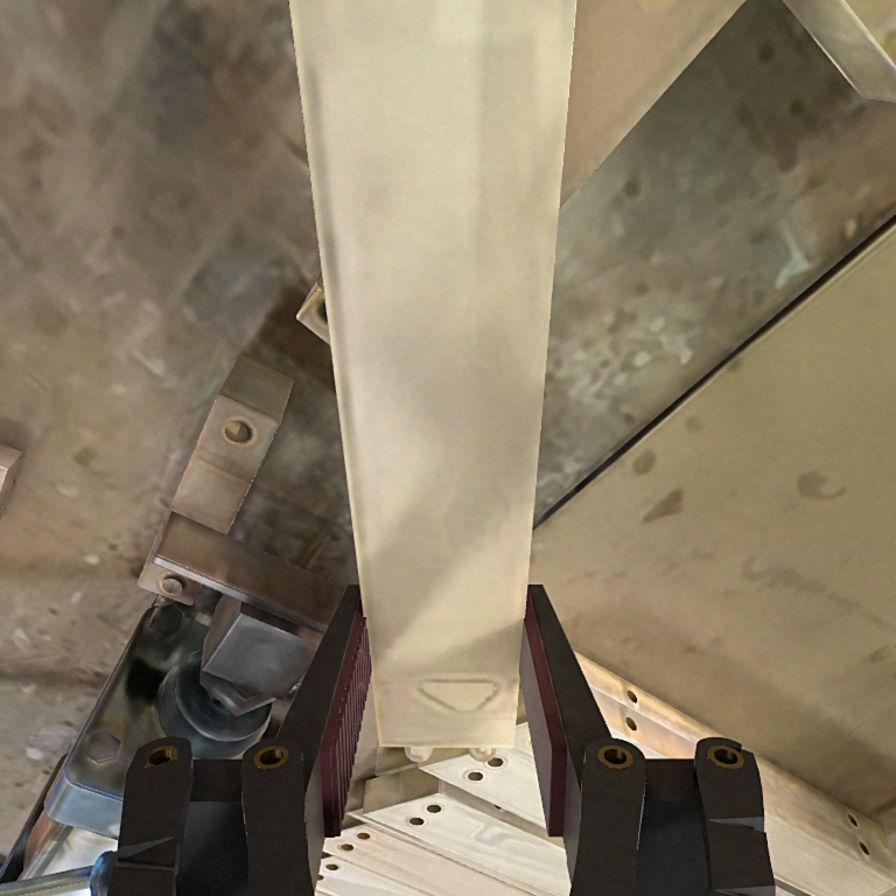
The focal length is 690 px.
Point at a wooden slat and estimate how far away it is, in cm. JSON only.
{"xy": [595, 672], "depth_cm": 36.2}
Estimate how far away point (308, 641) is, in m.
0.274
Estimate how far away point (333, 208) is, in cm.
12.0
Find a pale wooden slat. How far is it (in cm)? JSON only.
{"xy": [474, 231], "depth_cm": 12.2}
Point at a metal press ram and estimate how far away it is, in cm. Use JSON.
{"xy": [271, 617], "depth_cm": 27.2}
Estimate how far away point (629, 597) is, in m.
0.343
